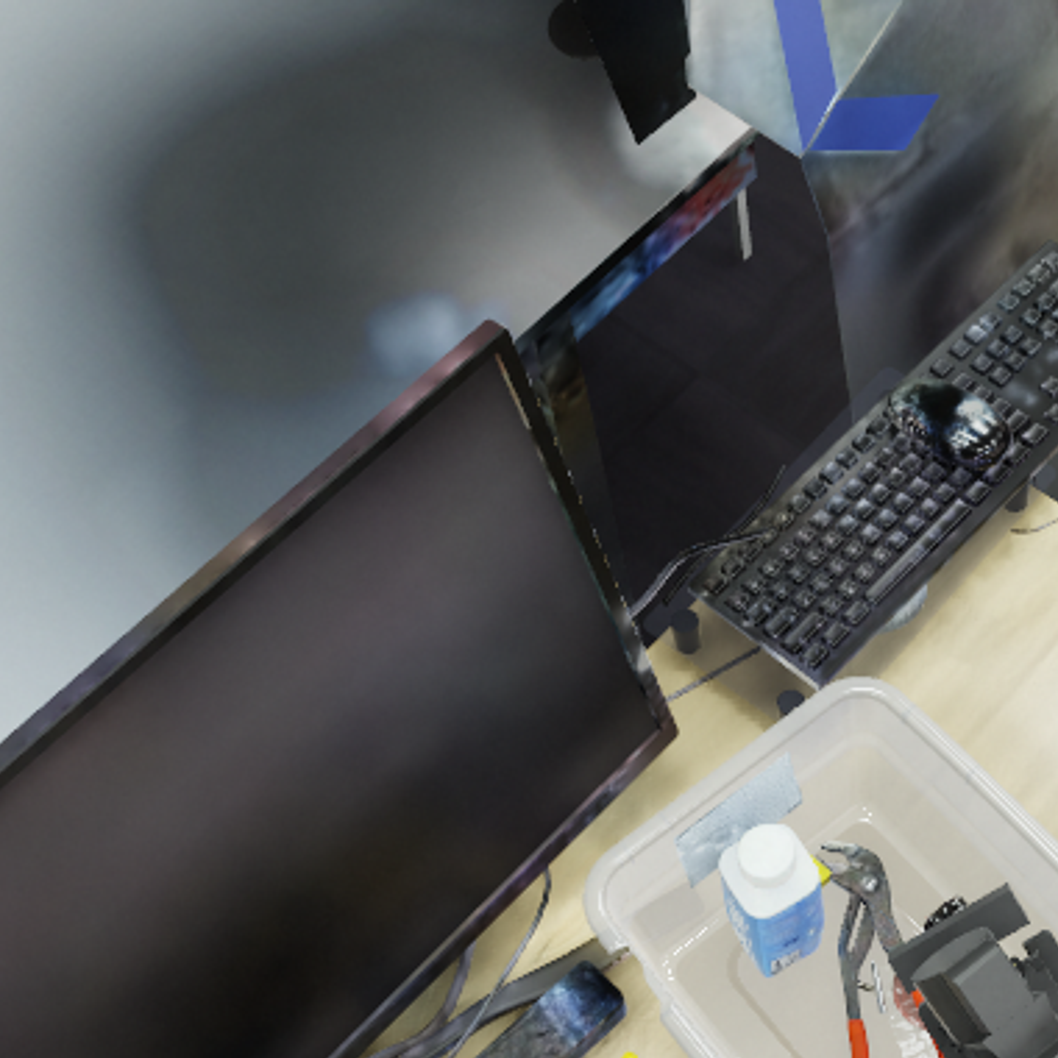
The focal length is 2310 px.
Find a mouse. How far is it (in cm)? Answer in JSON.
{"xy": [981, 432], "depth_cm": 177.6}
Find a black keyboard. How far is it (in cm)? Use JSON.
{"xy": [878, 483], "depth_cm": 180.3}
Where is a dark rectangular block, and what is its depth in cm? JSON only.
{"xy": [566, 1025], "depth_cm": 162.3}
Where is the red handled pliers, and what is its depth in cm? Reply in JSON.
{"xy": [878, 911], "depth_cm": 166.9}
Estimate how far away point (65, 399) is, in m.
1.959
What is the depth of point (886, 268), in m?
2.119
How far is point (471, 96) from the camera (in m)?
2.116
